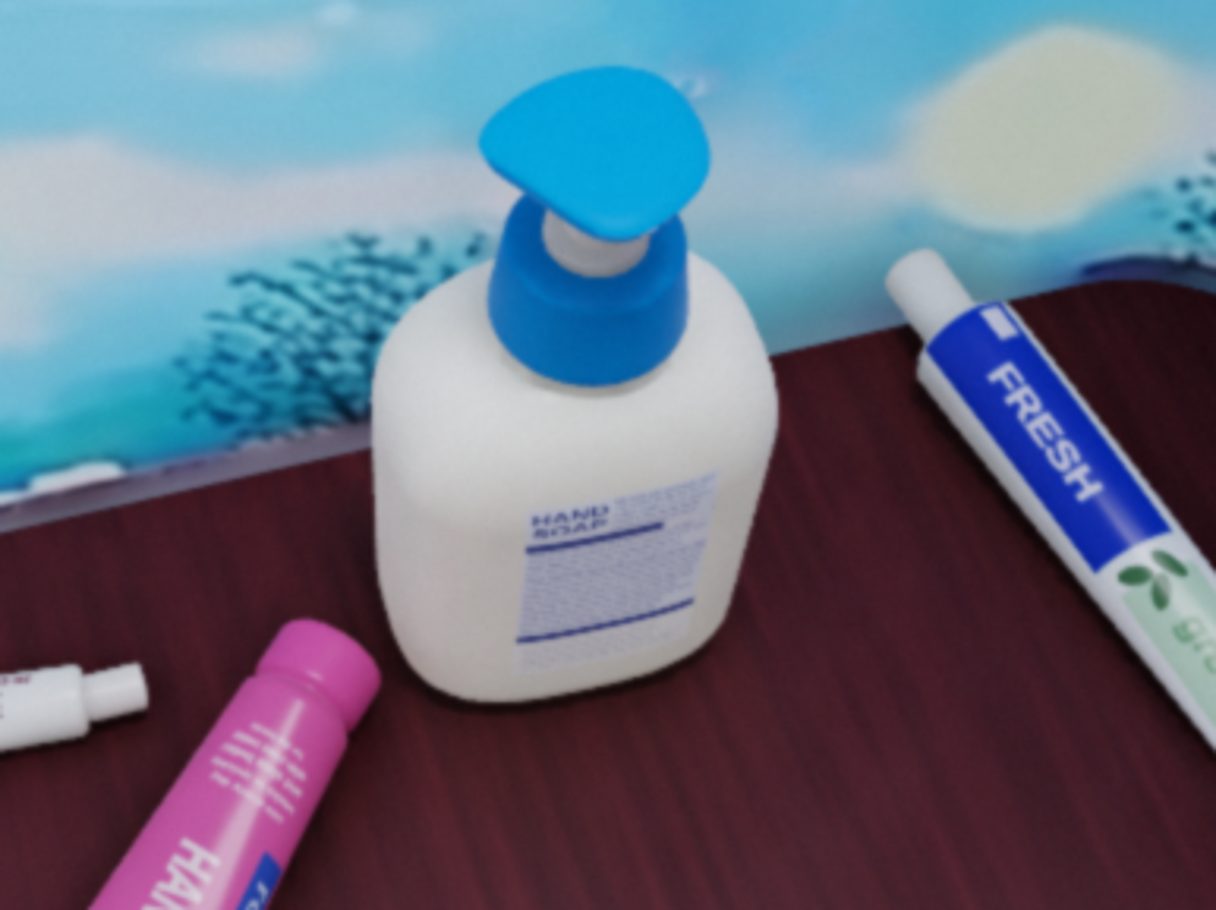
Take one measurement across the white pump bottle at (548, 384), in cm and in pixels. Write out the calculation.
Physical size ≈ 9.1 cm
Edge pixels: (372, 384), (774, 384)
Apparent size = 774 - 372 = 402 px
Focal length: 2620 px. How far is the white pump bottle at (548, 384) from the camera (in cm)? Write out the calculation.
Depth = focal length × physical size / apparent size = 2620 × 9.1 / 402 = 59.3 cm
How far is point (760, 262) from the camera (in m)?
0.717
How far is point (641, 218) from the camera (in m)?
0.511
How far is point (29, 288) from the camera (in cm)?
64.5
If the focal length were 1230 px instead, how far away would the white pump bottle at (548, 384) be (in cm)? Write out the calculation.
Depth = focal length × physical size / apparent size = 1230 × 9.1 / 402 = 27.8 cm
